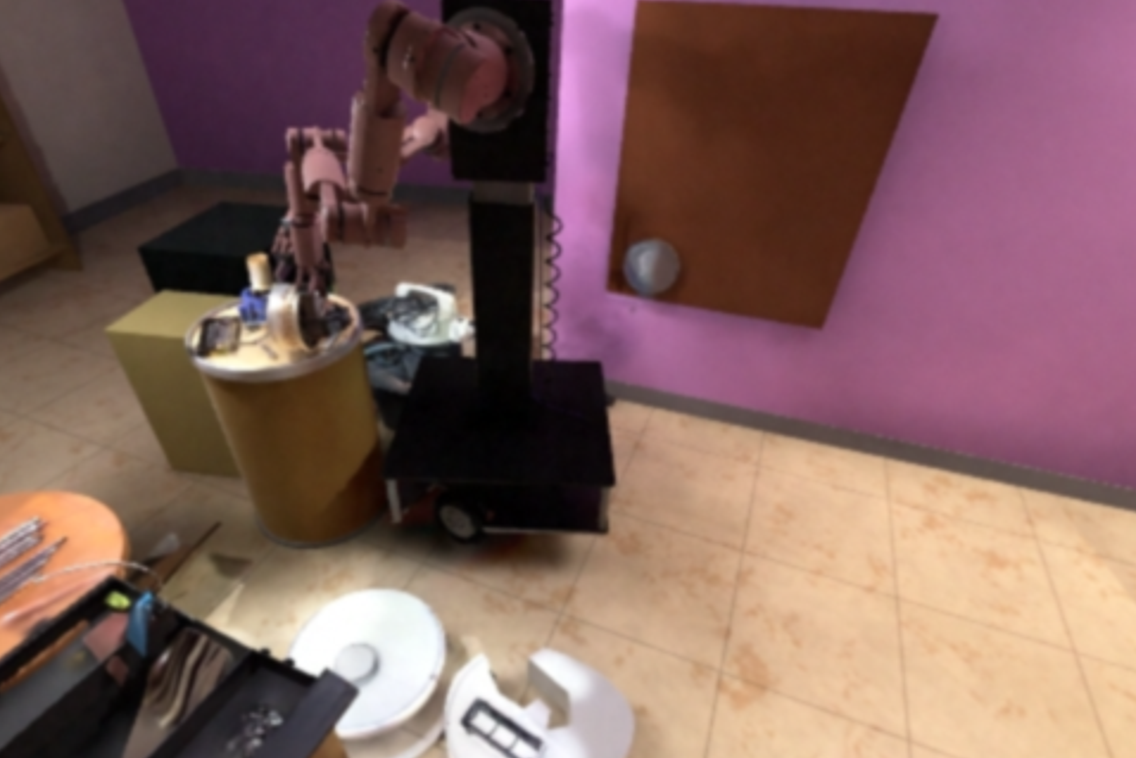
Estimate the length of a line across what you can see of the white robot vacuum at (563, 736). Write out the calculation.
Physical size ≈ 36.7 cm
Edge pixels: (446, 736), (631, 736)
Size in pixels = 631 - 446 = 185 px
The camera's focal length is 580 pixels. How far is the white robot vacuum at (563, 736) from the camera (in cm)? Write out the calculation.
Depth = focal length × physical size / size in pixels = 580 × 36.7 / 185 = 115.1 cm
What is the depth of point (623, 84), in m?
1.620
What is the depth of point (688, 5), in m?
1.466
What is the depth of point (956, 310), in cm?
167.9
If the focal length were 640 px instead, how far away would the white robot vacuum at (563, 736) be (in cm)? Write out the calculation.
Depth = focal length × physical size / size in pixels = 640 × 36.7 / 185 = 127.0 cm
